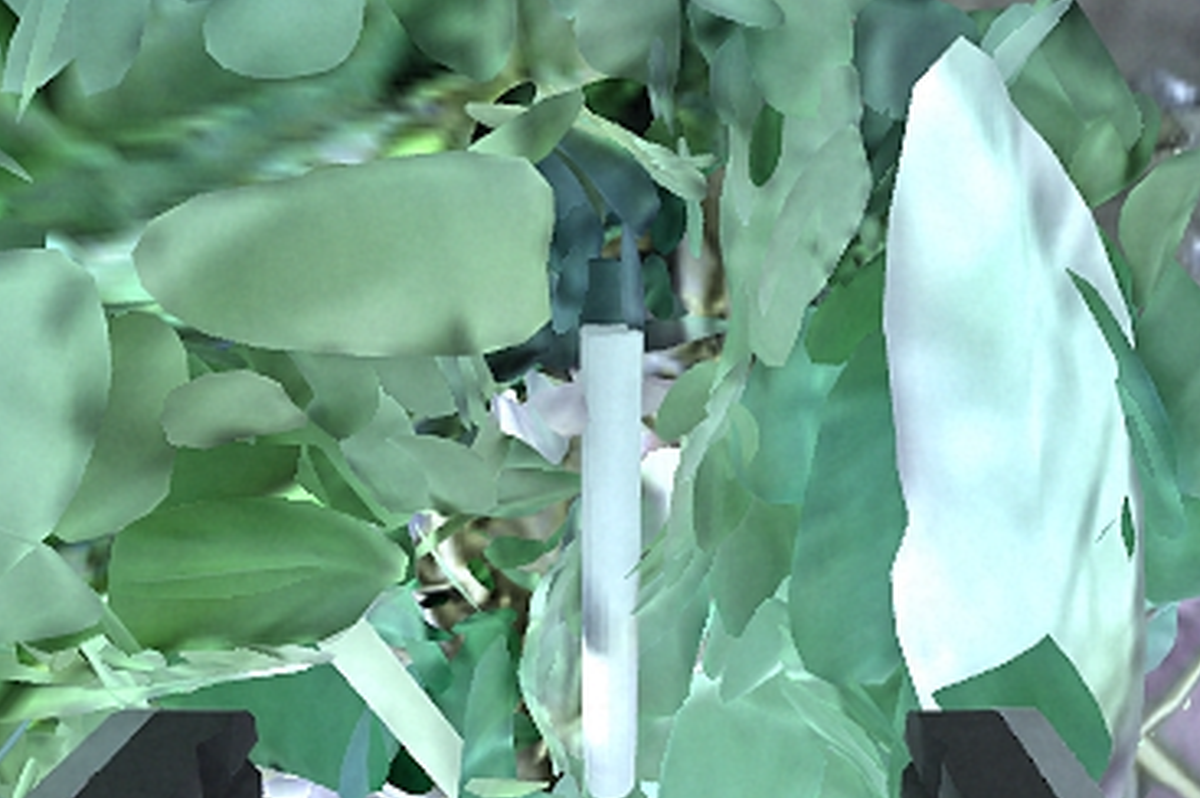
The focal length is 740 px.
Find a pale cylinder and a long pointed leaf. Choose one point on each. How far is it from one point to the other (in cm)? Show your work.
Pale cylinder: pixel (600, 475), depth: about 17.8 cm
Long pointed leaf: pixel (972, 430), depth: about 16.3 cm
Gap across the image: about 8.4 cm
Depth gap = 17.8 - 16.3 = 1.5 cm
Straight-line distance = sqrt(gap across the image^2 + depth gap^2) = sqrt(8.4^2 + 1.5^2) = 8.5 cm
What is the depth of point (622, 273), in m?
0.173
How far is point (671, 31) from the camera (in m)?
0.140
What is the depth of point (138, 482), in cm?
8.7
